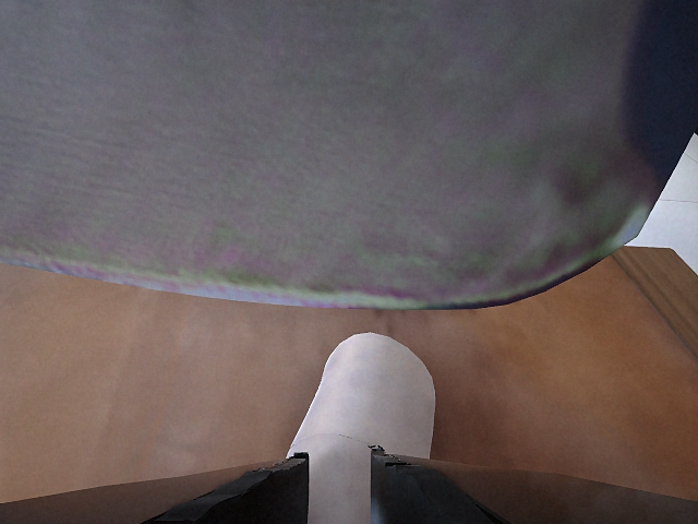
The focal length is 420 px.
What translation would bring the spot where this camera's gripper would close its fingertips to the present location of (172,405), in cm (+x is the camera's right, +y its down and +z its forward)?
(-4.5, -0.3, 3.6)

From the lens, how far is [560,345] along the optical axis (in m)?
0.145

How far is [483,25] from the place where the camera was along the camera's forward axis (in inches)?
2.14

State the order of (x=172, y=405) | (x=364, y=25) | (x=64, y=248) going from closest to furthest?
(x=364, y=25)
(x=64, y=248)
(x=172, y=405)

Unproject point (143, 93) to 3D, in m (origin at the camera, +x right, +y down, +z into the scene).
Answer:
(-0.031, -0.025, 0.062)

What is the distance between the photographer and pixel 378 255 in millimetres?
75

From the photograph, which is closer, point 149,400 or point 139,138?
point 139,138

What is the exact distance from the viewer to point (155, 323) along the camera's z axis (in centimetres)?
12.9

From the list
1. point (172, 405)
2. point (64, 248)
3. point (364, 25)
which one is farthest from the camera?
point (172, 405)

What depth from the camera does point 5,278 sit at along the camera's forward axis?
0.438 feet

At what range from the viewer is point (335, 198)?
69 mm

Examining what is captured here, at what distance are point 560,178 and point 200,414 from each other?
0.332 ft

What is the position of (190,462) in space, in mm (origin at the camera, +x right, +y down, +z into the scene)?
(-39, 49, 102)

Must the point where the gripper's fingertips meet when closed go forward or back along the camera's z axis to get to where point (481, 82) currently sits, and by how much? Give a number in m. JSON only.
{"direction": "back", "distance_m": 0.017}

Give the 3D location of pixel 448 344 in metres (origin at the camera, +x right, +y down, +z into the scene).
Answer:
(0.033, 0.028, 0.139)

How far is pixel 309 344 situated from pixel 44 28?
99mm

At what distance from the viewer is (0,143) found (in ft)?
0.220

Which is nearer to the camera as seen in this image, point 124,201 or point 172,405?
point 124,201

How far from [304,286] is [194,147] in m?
0.031

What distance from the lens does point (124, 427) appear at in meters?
0.106

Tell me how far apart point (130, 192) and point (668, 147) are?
3.37 inches

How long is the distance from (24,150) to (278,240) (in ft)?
0.142

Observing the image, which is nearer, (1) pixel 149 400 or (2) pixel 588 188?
(2) pixel 588 188

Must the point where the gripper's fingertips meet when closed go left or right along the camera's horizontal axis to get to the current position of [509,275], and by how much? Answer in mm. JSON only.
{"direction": "right", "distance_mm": 31}

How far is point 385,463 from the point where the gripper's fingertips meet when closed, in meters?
0.035

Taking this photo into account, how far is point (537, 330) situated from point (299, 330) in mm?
85

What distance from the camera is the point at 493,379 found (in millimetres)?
131
